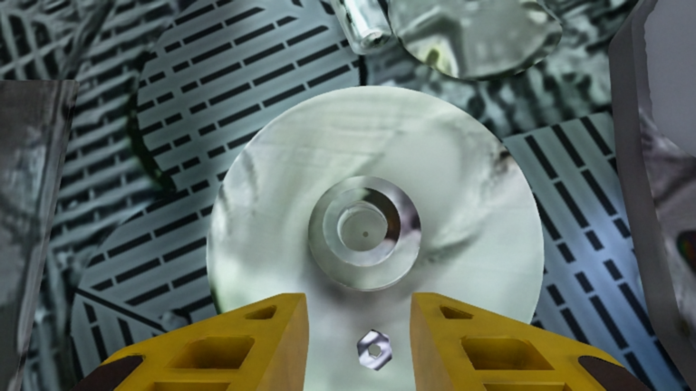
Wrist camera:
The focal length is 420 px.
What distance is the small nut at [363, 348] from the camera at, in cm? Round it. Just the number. 15
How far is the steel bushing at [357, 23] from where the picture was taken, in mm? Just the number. 226
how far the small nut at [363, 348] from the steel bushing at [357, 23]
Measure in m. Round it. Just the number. 0.16
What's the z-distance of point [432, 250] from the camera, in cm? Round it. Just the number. 16
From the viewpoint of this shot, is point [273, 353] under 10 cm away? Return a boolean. True
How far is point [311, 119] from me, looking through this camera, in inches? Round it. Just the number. 7
